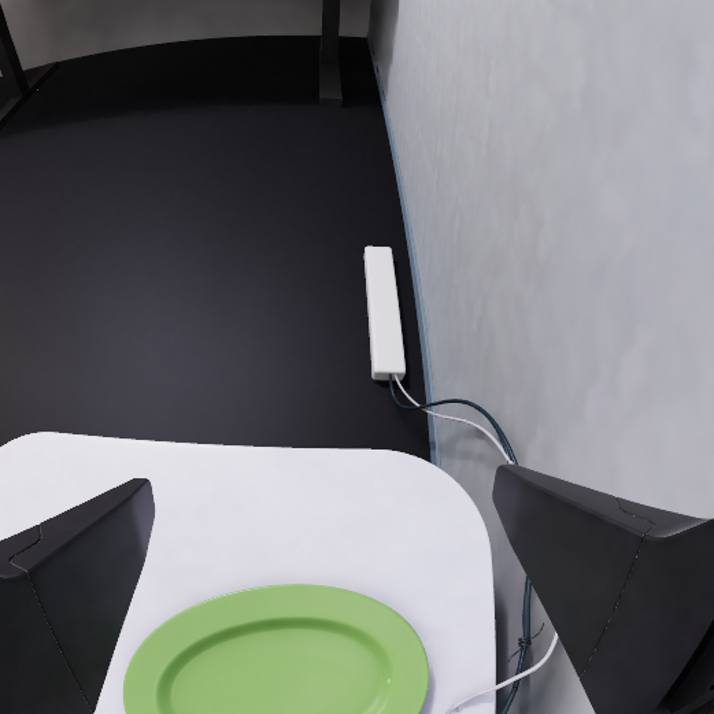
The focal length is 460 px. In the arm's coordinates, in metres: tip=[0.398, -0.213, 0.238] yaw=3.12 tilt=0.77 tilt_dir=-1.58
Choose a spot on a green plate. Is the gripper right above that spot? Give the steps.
Green plate: pixel (252, 690)
Going straight down, the gripper lands at: (310, 571)
Gap right in the picture ≈ -0.046 m
Gap up in the picture ≈ -0.096 m
Picture right, in the arm's axes = (cos(yaw), sin(yaw)) = (cos(3.12), sin(3.12)) = (-1.000, 0.022)
Picture up, in the arm's axes = (-sin(yaw), cos(yaw)) = (-0.022, -1.000)
Move = gap right × picture right + gap up × picture up = -0.046 × (-1.000, 0.022) + (-0.096) × (-0.022, -1.000) = (0.048, 0.095) m
New position = tip + move = (0.398, -0.213) + (0.048, 0.095) = (0.446, -0.118) m
Length of the move = √(0.048² + 0.095²) = 0.106 m
Lined up (within 0.02 m)? 0.106 ≥ 0.02, so no
